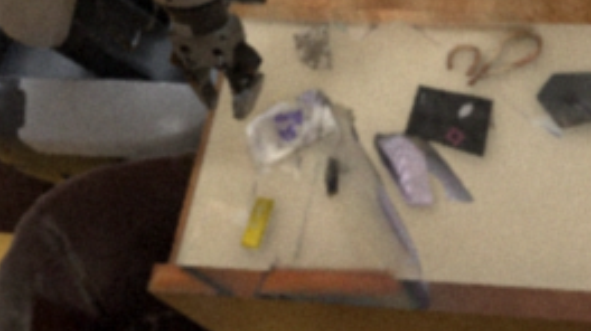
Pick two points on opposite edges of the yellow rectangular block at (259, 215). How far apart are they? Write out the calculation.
Physical size ≈ 6.2 cm
Opposite edges: (249, 248), (266, 197)
Size in the image = sqrt((266 - 249)^2 + (248 - 197)^2) = 54 px
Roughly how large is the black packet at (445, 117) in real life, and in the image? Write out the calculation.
Physical size ≈ 9.6 cm
Opposite edges: (412, 109), (487, 128)
Size in the image = sqrt((487 - 412)^2 + (128 - 109)^2) = 77 px
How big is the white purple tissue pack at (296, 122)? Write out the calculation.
Physical size ≈ 11.2 cm
Opposite edges: (248, 149), (328, 106)
Size in the image = sqrt((328 - 248)^2 + (149 - 106)^2) = 91 px
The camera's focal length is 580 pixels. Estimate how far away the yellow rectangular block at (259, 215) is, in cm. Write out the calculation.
Depth = focal length * physical size / size in the image = 580 * 6.2 / 54 = 66.6 cm
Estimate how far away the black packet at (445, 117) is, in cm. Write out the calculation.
Depth = focal length * physical size / size in the image = 580 * 9.6 / 77 = 72.3 cm
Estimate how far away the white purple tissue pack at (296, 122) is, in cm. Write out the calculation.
Depth = focal length * physical size / size in the image = 580 * 11.2 / 91 = 71.4 cm
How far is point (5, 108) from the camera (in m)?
1.27
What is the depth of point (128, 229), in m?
1.36
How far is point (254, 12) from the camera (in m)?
0.82
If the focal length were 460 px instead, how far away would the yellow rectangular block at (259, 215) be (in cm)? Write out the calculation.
Depth = focal length * physical size / size in the image = 460 * 6.2 / 54 = 52.8 cm
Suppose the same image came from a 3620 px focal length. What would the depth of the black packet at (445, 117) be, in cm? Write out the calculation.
Depth = focal length * physical size / size in the image = 3620 * 9.6 / 77 = 451.3 cm
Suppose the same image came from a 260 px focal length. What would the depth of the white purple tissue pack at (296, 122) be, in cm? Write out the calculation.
Depth = focal length * physical size / size in the image = 260 * 11.2 / 91 = 32.0 cm
